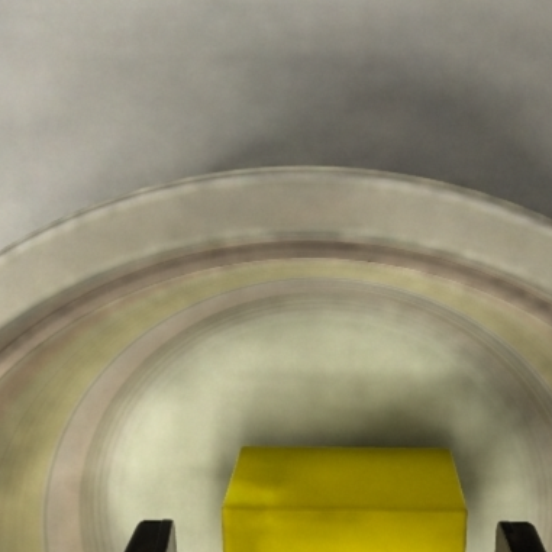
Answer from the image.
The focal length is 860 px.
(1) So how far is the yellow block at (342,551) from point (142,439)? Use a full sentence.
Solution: The estimated distance from point (142,439) to the yellow block at (342,551) is 51 millimeters.
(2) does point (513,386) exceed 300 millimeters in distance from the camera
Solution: No.
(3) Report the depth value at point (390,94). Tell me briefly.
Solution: The camera's distance to point (390,94) comes out to 163 millimeters.
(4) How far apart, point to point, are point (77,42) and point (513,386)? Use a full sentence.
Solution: The real-world distance between point (77,42) and point (513,386) is approximately 106 millimeters.
